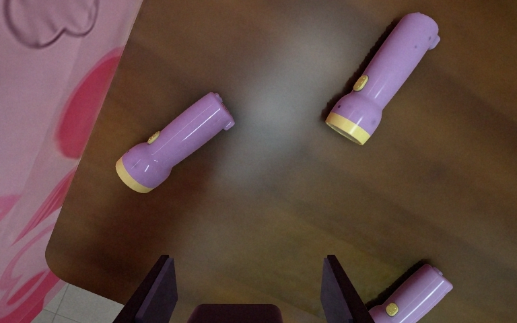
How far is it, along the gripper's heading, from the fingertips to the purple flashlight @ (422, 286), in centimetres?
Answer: 12.7 cm.
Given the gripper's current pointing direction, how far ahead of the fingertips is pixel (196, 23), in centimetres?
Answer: About 14.3 cm along the axis.
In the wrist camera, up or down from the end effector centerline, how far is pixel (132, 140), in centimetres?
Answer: You need 5.3 cm up.
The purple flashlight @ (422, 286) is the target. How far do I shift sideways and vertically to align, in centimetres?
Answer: Roughly 20.5 cm right and 12.3 cm down.
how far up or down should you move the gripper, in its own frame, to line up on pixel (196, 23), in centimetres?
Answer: It's 16.7 cm up.
